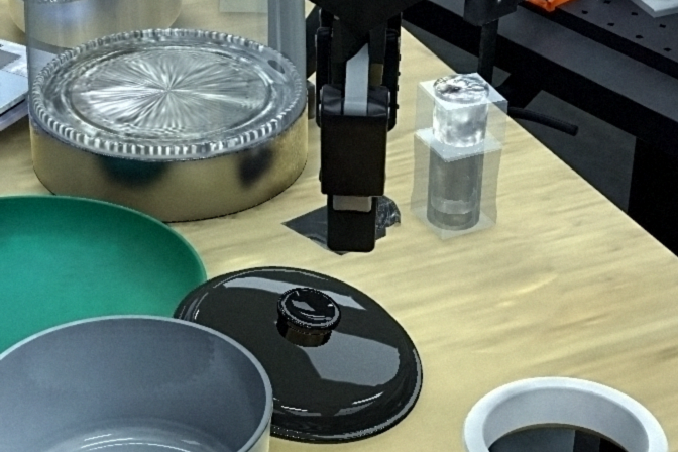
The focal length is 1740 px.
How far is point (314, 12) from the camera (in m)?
1.03
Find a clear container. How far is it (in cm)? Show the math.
Pixel: (469, 123)
Opposite edges: (453, 237), (463, 73)
Apparent size = sqrt((463 - 453)**2 + (237 - 73)**2) = 164 px
Actual size ~ 8.9 cm
Distance = focal length * actual size / apparent size = 1740 * 8.9 / 164 = 94.4 cm
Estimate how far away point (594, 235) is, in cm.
95.2
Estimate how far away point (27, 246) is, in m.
0.92
